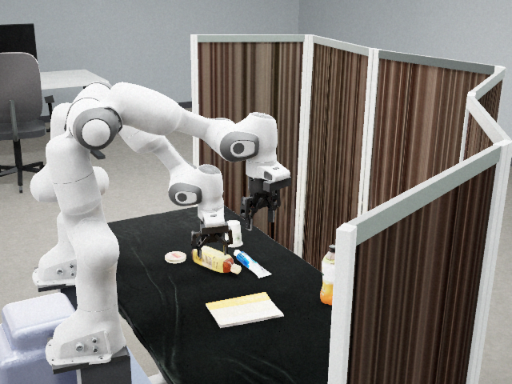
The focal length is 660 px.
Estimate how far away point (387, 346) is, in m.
0.980
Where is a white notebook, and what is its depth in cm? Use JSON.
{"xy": [233, 313], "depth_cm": 209.0}
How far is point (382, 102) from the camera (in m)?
2.458
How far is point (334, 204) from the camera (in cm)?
285.4
